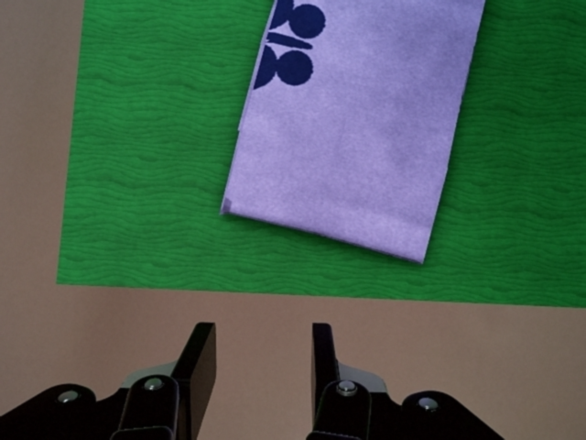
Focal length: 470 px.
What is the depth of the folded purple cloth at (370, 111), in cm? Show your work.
True size: about 16.0 cm
Edge pixels: (250, 82), (454, 132)
Size in the image = sqrt((454 - 250)^2 + (132 - 82)^2) = 210 px
Distance from the camera = focal length * true size / size in the image = 470 * 16.0 / 210 = 35.8 cm
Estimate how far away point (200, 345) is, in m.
0.142
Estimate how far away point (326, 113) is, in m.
0.358
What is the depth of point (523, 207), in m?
0.367
